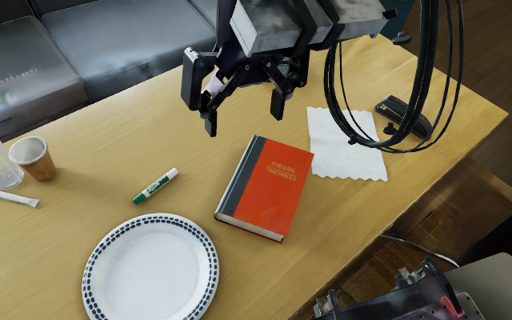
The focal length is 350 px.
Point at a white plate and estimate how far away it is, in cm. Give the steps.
Pixel: (135, 270)
Edges: (86, 266), (219, 266)
Size in the image = 219 − 86 = 133 px
Physical size ≈ 26.2 cm
Distance = focal length × physical size ÷ size in the image = 350 × 26.2 ÷ 133 = 68.9 cm
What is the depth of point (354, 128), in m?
0.994
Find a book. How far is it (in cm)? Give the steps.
Pixel: (273, 199)
Edges: (233, 175), (299, 199)
Size in the image = √((299 − 233)² + (199 − 175)²) = 70 px
Physical size ≈ 16.0 cm
Distance = focal length × physical size ÷ size in the image = 350 × 16.0 ÷ 70 = 80.0 cm
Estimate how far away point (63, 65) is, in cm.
151.0
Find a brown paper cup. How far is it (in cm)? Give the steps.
Pixel: (32, 154)
Edges: (25, 170), (47, 143)
Size in the image = √((47 − 25)² + (170 − 143)²) = 35 px
Physical size ≈ 7.4 cm
Distance = focal length × physical size ÷ size in the image = 350 × 7.4 ÷ 35 = 74.0 cm
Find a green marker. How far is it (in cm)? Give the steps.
Pixel: (162, 178)
Edges: (133, 202), (176, 170)
Size in the image = √((176 − 133)² + (202 − 170)²) = 54 px
Physical size ≈ 12.4 cm
Distance = focal length × physical size ÷ size in the image = 350 × 12.4 ÷ 54 = 80.4 cm
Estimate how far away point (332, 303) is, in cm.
57.8
